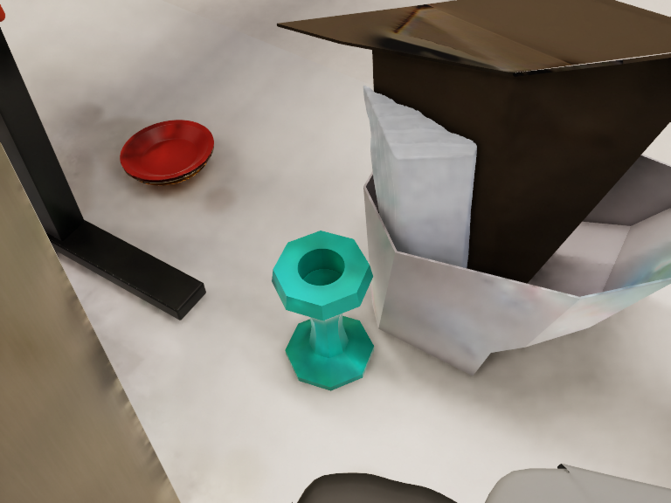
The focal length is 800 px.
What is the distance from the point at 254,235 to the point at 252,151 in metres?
0.21

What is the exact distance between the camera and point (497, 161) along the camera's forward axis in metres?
0.94

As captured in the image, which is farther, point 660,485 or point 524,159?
point 660,485

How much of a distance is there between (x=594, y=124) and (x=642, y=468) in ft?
1.64

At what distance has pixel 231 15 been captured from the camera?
1841 millimetres

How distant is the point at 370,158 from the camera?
1518 mm

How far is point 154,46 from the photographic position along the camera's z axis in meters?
1.78

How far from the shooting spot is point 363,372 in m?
1.21

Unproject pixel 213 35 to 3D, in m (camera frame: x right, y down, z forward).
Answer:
(-0.272, -0.483, 1.794)

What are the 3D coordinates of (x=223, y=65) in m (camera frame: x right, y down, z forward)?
(-0.241, -0.400, 1.724)

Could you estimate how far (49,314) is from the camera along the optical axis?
700mm

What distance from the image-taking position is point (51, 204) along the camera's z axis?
4.308ft

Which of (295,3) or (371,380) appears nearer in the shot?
(371,380)

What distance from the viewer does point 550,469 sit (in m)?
0.61

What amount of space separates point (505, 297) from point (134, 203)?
756mm

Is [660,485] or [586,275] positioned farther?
[586,275]

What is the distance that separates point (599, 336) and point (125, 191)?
87.2cm

